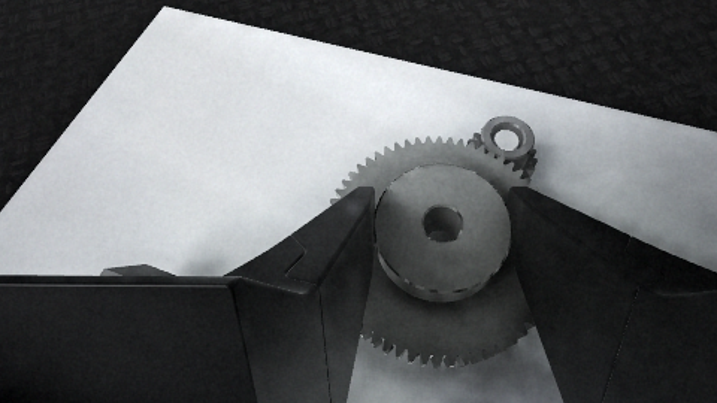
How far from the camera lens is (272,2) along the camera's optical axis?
0.651ft

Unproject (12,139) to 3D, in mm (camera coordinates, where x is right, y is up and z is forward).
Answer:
(-132, 24, 176)

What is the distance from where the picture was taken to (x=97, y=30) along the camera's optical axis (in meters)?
0.199

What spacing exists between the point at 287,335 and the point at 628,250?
0.054m

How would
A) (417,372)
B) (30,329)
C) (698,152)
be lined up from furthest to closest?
(698,152) → (417,372) → (30,329)

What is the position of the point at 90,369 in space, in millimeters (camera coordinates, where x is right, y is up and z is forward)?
(-24, -15, 42)

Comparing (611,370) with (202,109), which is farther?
(202,109)

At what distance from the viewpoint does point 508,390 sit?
0.378ft

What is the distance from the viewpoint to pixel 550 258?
0.264 ft

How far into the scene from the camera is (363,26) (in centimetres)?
18.7

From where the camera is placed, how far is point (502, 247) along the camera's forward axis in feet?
0.327

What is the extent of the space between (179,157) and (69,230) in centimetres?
4.1

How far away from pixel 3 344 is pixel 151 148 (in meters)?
0.130

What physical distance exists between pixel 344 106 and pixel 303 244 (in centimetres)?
9.8

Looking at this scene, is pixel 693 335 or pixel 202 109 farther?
pixel 202 109

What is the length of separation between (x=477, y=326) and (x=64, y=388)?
0.083m

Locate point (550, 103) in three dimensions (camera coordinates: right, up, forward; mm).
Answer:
(71, 36, 154)

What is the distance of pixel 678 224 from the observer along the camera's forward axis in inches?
5.11

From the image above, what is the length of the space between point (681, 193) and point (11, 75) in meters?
0.262

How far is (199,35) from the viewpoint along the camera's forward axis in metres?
0.183

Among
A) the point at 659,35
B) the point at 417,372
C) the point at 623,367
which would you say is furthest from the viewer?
the point at 659,35

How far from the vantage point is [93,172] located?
15.8 cm

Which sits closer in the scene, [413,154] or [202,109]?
[413,154]
